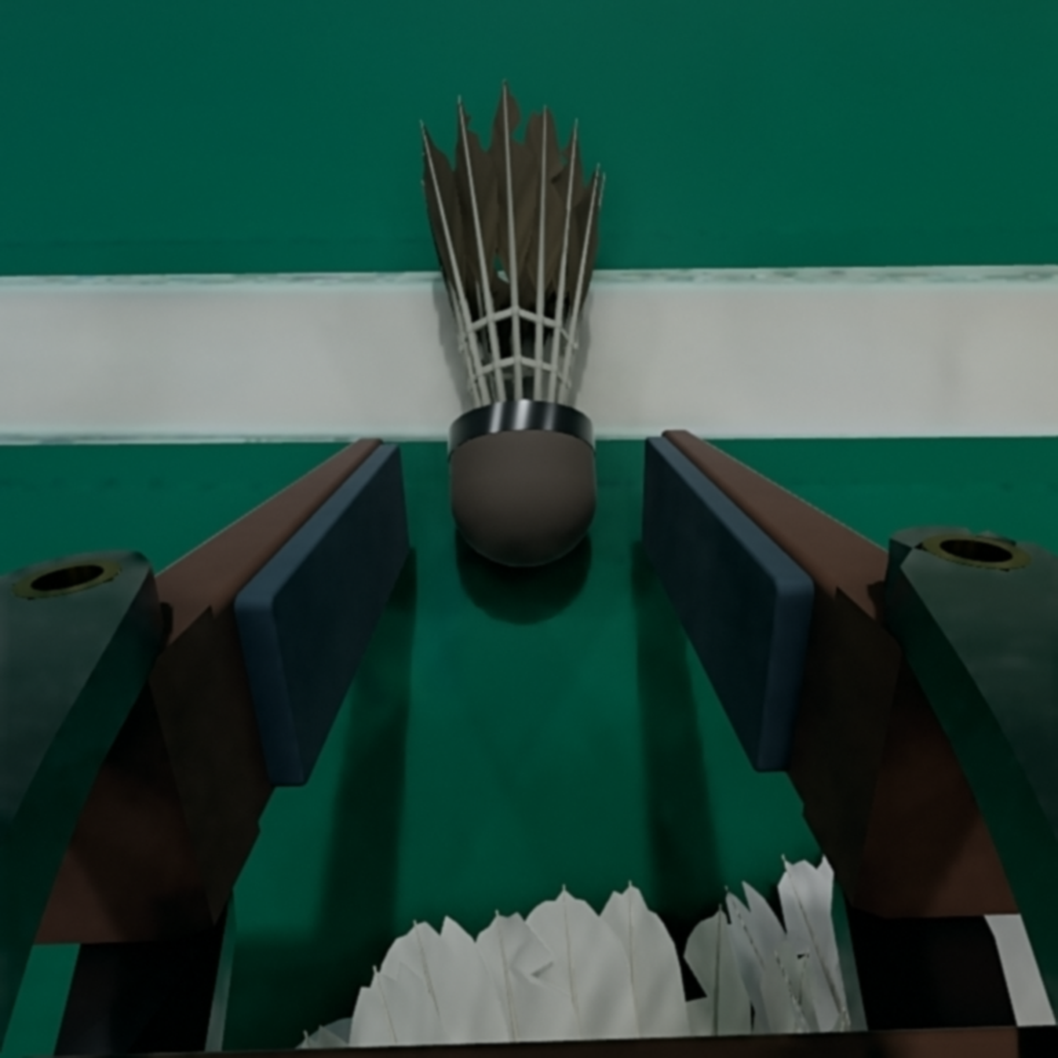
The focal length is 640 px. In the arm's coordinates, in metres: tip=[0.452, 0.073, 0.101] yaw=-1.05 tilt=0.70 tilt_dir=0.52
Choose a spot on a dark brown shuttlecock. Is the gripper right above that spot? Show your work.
Dark brown shuttlecock: pixel (548, 218)
Going straight down, the gripper lands at: (525, 523)
Gap right in the picture ~ 0.006 m
Gap up in the picture ~ 0.048 m
Picture right, in the arm's axes = (cos(yaw), sin(yaw)) = (cos(-1.05), sin(-1.05)) = (0.498, -0.867)
Picture up, in the arm's axes = (-sin(yaw), cos(yaw)) = (0.867, 0.498)
Move = gap right * picture right + gap up * picture up = 0.006 * (0.498, -0.867) + 0.048 * (0.867, 0.498) = (0.045, 0.019) m
New position = tip + move = (0.452, 0.073) + (0.045, 0.019) = (0.497, 0.092) m
Distance to move = sqrt(0.045**2 + 0.019**2) = 0.049 m
Lined up (within 0.02 m)? 0.049 >= 0.02, so no
